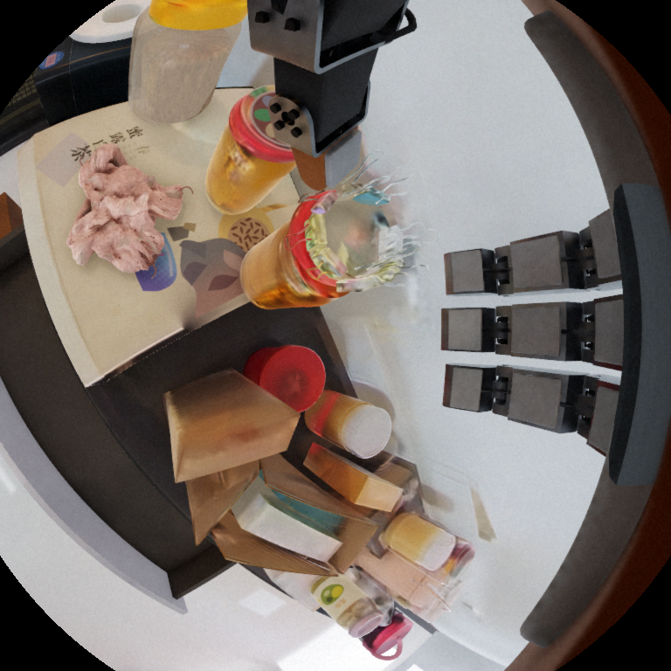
Can you tell me which is farther away, the point at (217, 152) or the green label jar at pixel (342, 603)? -> The green label jar at pixel (342, 603)
What depth would a depth sensor at the camera report for the pink cloth at pixel (121, 211)? -> About 175 mm
Depth of the orange box at pixel (384, 500) from the viewer? -> About 330 mm
What's the camera-distance offset of the tall narrow cardboard box at pixel (216, 422) beyond the point at (337, 104)? -> About 140 mm
what is distance of the point at (281, 253) to the camera -> About 187 mm
how much deeper in the frame is the point at (153, 350) than the point at (576, 257) -> About 126 mm
